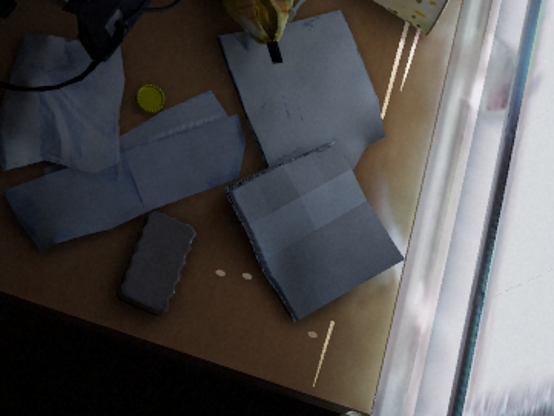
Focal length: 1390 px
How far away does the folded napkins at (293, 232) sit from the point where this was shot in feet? ~5.1ft.
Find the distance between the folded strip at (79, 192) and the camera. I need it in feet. ~4.9ft.
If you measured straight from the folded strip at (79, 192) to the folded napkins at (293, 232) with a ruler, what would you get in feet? ~0.8ft.
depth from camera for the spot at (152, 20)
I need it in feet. ~5.2ft.
